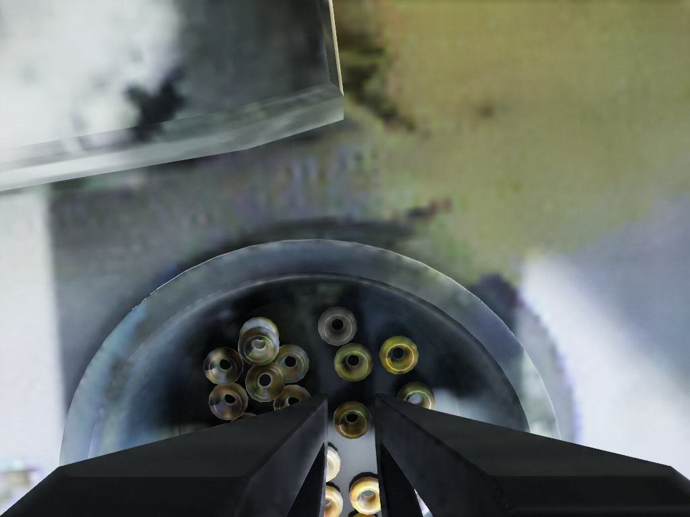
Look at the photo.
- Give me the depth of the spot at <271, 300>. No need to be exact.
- 10 centimeters
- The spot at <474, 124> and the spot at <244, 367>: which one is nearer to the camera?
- the spot at <474, 124>
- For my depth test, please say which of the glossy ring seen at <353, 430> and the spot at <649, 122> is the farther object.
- the glossy ring seen at <353, 430>
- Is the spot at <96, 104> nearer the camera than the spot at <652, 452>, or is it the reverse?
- the spot at <96, 104>
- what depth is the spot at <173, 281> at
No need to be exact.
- 8 centimeters
